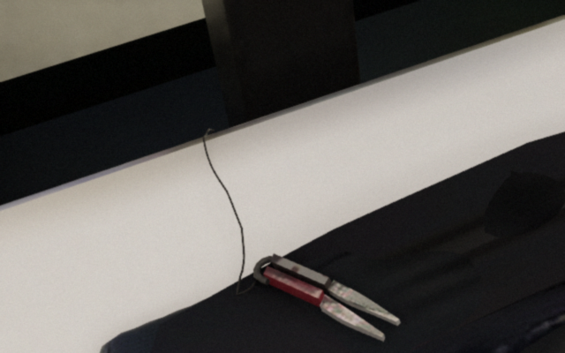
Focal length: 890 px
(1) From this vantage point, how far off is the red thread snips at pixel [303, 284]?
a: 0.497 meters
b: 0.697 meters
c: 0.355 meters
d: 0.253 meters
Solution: a: 0.497 meters
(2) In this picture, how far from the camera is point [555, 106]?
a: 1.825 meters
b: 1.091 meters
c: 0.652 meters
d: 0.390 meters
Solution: c: 0.652 meters
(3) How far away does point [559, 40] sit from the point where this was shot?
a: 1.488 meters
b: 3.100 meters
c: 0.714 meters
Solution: c: 0.714 meters
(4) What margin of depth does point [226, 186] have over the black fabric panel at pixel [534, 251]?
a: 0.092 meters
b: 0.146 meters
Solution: b: 0.146 meters
